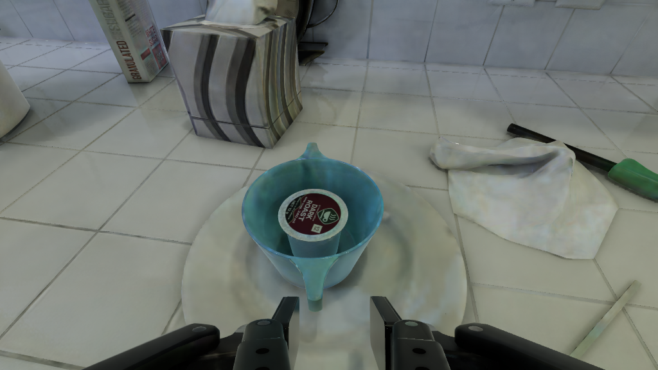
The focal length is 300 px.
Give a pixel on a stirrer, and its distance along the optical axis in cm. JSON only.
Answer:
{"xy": [637, 284], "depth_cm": 23.8}

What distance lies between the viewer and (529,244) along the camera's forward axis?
26.7 centimetres

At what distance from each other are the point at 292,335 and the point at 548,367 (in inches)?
3.12

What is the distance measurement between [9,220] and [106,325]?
0.592 feet

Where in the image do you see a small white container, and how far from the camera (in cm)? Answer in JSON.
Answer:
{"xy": [316, 211], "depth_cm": 21.6}

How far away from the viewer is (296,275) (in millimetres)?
201

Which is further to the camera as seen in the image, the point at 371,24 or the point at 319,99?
the point at 371,24

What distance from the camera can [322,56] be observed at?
2.001 ft

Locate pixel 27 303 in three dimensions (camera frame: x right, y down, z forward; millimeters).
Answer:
(-231, 91, 228)

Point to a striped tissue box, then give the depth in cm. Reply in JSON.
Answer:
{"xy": [231, 75], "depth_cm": 31.8}

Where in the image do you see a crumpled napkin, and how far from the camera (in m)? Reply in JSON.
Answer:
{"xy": [517, 211], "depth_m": 0.291}

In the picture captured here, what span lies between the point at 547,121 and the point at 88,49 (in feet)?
2.900

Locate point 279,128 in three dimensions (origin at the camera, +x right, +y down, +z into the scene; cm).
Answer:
(-6.4, -7.3, 38.4)

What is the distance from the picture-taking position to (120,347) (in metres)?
0.205

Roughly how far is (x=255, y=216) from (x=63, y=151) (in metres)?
0.324

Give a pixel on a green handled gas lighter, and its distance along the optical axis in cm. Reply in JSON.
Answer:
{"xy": [639, 174], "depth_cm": 31.1}

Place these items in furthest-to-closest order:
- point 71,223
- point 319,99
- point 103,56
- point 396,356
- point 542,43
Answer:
point 103,56, point 542,43, point 319,99, point 71,223, point 396,356

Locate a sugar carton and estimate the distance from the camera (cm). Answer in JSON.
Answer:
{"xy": [133, 36], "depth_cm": 47.6}

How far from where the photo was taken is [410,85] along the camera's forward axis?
0.515 meters

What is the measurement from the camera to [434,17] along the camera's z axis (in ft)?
1.753

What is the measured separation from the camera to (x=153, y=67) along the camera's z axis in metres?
0.529

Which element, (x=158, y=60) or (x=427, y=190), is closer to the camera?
(x=427, y=190)

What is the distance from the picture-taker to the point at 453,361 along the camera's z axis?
87mm
